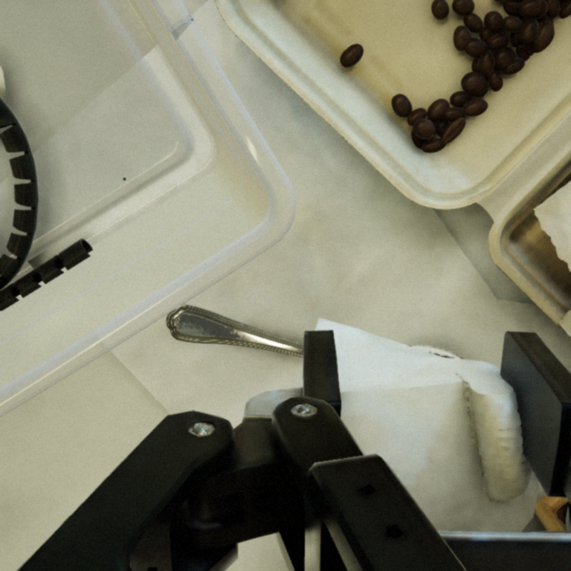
1. Need depth of the point at column 358, row 14 from the camera.
1: 58.1cm
2: 30.6cm
2
2. Camera distance of the short black cable wrap seen at column 71, row 255?
1: 7.3cm
2: 68.4cm
3: 32.4cm
4: 15.3cm
3
3. How much distance separates the camera from the metal spoon seen at column 221, row 331?
1: 55.7cm
2: 89.2cm
3: 21.8cm
4: 34.8cm
4
4. From where this photo was taken, how far away is the point at column 356, row 13?
1: 43.4cm
2: 30.5cm
2
5. From this vantage point, how far off is the coffee bean seen at column 349, row 53?
1: 19.6cm
2: 8.0cm
3: 12.5cm
4: 30.8cm
4
